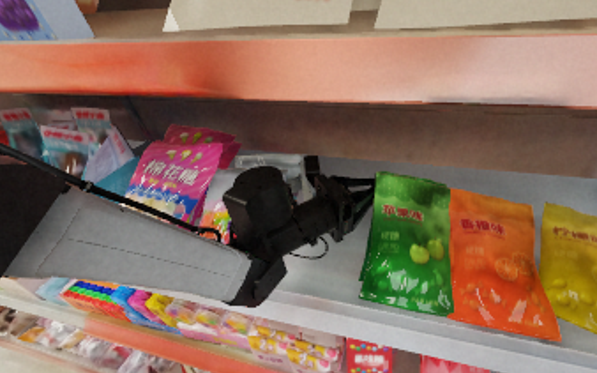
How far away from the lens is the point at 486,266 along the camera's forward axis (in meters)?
0.30

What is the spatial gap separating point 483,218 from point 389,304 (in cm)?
19.2

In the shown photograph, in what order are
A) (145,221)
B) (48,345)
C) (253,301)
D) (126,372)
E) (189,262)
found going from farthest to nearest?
(48,345) → (126,372) → (253,301) → (189,262) → (145,221)

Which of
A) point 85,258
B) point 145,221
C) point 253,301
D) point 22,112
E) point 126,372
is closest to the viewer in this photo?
point 85,258

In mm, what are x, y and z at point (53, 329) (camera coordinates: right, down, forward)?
(-890, 559, 1176)

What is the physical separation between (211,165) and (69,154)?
246mm

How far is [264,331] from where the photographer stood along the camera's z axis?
0.55 metres

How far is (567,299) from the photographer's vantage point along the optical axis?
0.25 metres

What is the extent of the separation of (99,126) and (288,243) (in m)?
0.45

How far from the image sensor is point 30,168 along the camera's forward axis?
0.516ft

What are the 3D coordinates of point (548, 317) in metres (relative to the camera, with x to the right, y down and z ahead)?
(0.291, 0.152, 0.249)

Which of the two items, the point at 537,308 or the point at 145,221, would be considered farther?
the point at 537,308

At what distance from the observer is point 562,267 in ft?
0.89

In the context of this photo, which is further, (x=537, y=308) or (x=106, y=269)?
(x=537, y=308)

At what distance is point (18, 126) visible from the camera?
0.61 meters

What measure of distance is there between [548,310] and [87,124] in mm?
799

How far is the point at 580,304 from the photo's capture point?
24.2 cm

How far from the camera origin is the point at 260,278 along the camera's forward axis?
31.9 centimetres

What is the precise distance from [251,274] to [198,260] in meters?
0.07

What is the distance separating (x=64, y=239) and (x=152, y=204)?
1.154 ft

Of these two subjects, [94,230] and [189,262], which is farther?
[189,262]

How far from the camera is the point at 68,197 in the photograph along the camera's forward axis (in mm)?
181

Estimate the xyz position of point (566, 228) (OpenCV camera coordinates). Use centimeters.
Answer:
(37.9, 5.9, 31.4)
